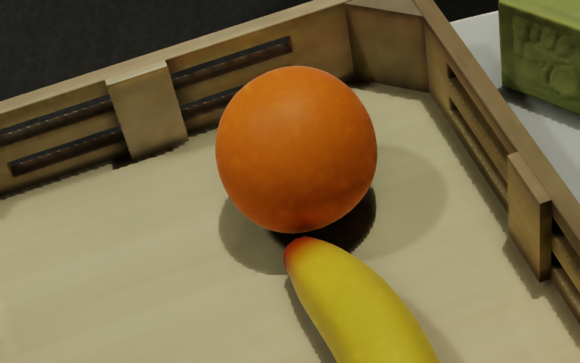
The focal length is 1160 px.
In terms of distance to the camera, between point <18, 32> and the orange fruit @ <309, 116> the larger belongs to point <18, 32>.
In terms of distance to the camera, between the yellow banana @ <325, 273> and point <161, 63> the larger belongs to point <161, 63>.
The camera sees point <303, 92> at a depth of 48.3 centimeters.
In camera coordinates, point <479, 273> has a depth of 49.2 centimeters.
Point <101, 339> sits 49.8 centimeters from the camera.
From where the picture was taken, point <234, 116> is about 49.0 centimeters away.
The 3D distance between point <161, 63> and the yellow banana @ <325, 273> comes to 14.3 centimeters.
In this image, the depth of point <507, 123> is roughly 48.3 centimeters.
